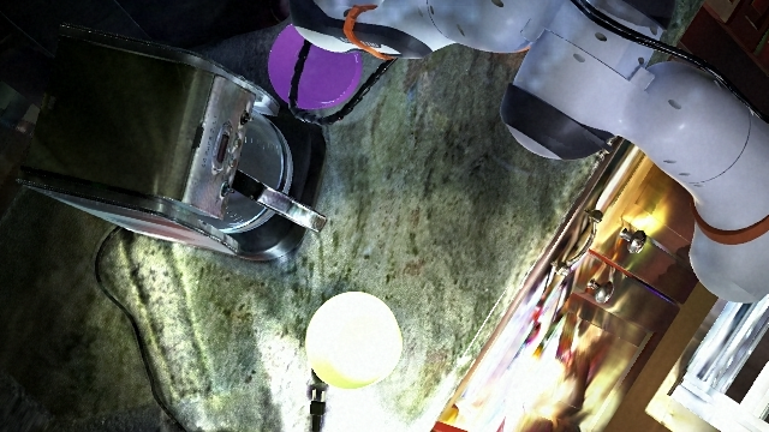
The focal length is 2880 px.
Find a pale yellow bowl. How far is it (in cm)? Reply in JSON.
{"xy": [368, 341], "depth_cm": 351.1}
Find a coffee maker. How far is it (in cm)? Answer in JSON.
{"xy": [121, 167], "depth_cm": 327.4}
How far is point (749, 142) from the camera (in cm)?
292.6
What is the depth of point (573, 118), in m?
2.866
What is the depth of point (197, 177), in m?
3.281
